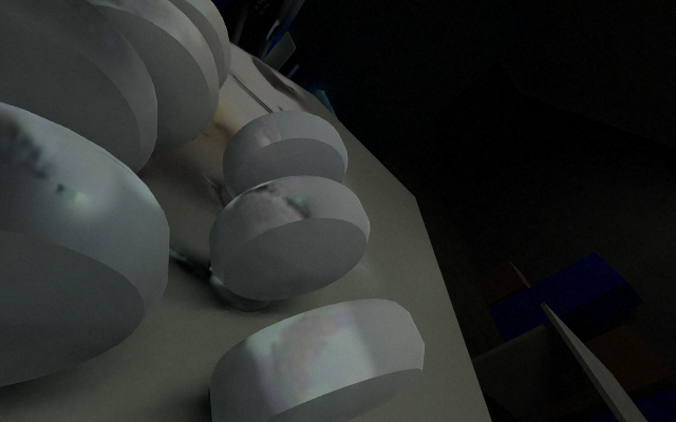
### Check whether the distance from the camera to the lamp housing located at [305, 217] exceeds 10 cm.
(A) Yes
(B) No
A

### farther from camera: pixel [67, 1] or pixel [144, 6]?
(A) pixel [67, 1]
(B) pixel [144, 6]
B

### Pixel [257, 273] is how far from the camera?
(A) 23.3 cm
(B) 11.5 cm
(C) 5.7 cm
(D) 2.8 cm
A

### Verify: pixel [222, 409] has smaller depth from the camera than pixel [209, 116].
(A) Yes
(B) No
A

### Need the closer of pixel [280, 240] and pixel [26, 234] to the camera.
(A) pixel [280, 240]
(B) pixel [26, 234]
B

